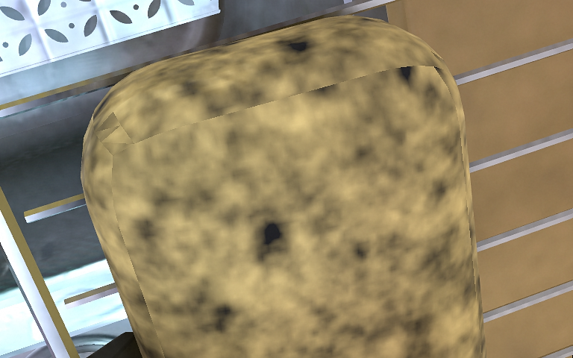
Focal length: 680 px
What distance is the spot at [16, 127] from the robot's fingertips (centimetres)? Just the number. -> 35.1
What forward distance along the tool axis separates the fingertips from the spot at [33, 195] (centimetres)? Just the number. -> 20.8
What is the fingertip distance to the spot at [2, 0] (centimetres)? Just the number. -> 34.6
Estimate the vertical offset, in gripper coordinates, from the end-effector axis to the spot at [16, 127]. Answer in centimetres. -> 8.4 down
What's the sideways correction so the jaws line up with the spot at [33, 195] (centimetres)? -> 15.9 left
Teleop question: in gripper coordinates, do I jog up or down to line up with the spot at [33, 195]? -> down
